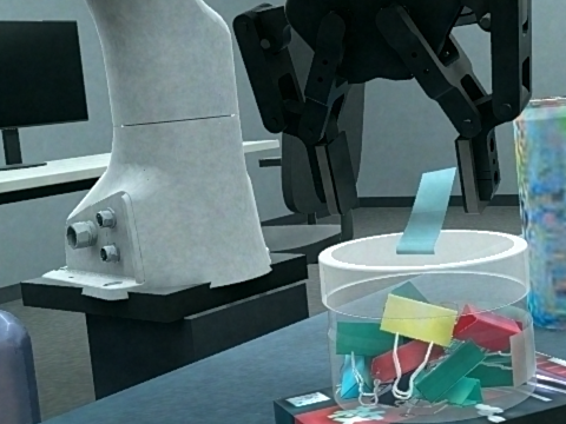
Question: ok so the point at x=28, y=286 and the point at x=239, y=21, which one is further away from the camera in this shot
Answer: the point at x=28, y=286

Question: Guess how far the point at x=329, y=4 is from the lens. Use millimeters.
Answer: approx. 433 millimetres

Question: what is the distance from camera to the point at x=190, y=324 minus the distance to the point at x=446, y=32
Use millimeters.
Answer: approx. 365 millimetres

